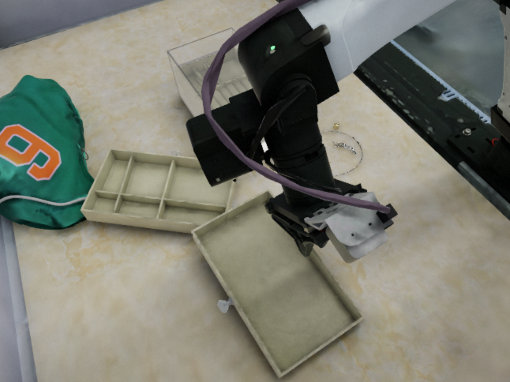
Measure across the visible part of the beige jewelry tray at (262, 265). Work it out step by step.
Actual size ~ 23.2 cm
Edges: (219, 215), (319, 349)
Apparent size = sqrt((319 - 219)**2 + (349 - 215)**2) = 167 px
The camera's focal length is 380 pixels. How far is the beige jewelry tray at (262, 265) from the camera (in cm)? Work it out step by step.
Depth = focal length * actual size / apparent size = 380 * 23.2 / 167 = 52.8 cm
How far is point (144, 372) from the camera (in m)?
0.498
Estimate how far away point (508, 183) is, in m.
0.611
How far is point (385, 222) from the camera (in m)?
0.350
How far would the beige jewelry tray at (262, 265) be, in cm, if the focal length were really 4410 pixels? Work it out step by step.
Depth = focal length * actual size / apparent size = 4410 * 23.2 / 167 = 612.6 cm
